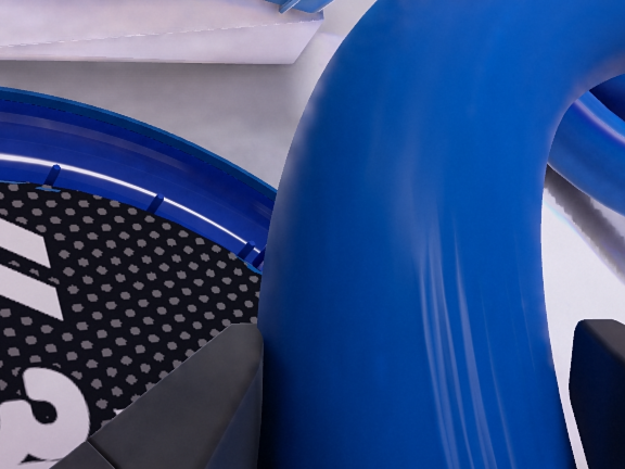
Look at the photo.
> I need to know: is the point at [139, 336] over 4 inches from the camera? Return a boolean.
true
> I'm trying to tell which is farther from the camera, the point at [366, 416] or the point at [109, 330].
the point at [109, 330]
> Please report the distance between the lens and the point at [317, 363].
approx. 3.7 inches
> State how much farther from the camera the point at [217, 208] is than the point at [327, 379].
approx. 8.7 inches
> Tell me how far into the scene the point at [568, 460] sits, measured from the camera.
approx. 3.7 inches
